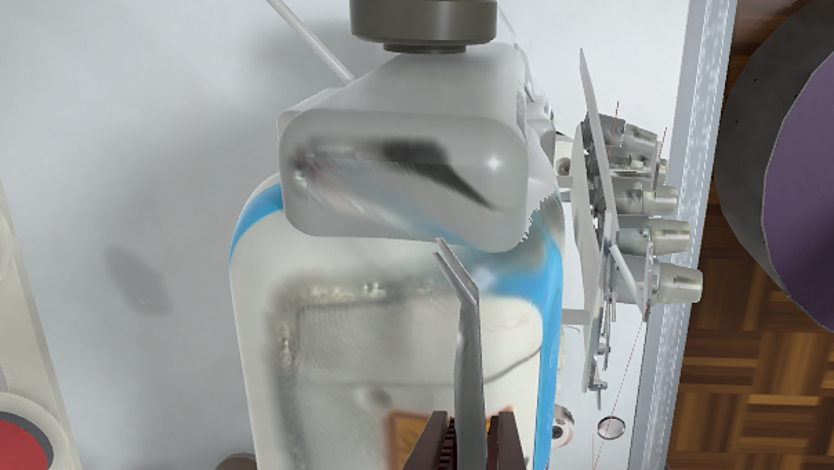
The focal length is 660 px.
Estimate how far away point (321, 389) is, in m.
0.20
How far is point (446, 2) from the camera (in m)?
0.31
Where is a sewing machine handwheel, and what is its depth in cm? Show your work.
Position in the image: (388, 20)
Opposite edges: (350, 21), (496, 21)
Span in the image = 496 - 350 = 146 px
True span: about 7.3 cm
Distance = focal length * true span / span in the image = 660 * 7.3 / 146 = 33.0 cm
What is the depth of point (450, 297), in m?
0.19
